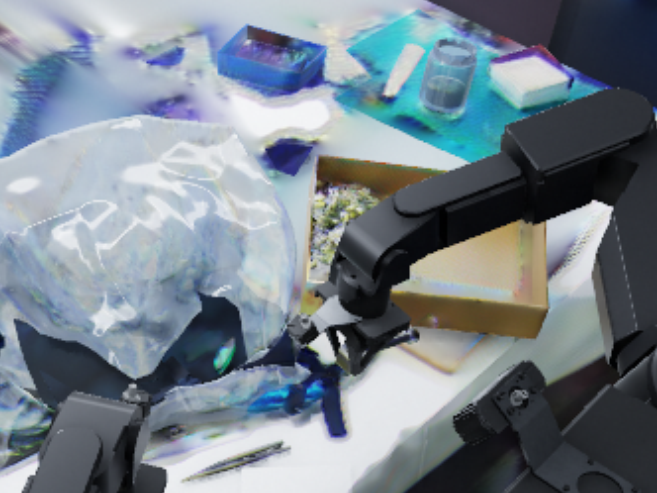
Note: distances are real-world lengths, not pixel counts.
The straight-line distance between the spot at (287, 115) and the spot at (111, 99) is thirty centimetres.
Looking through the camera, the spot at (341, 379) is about one hundred fifty-six centimetres away.
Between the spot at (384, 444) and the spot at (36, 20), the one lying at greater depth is the spot at (36, 20).
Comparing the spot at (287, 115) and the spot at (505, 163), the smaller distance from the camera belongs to the spot at (505, 163).
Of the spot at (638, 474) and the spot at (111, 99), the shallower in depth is the spot at (638, 474).
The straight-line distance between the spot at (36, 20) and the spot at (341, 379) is one hundred three centimetres.
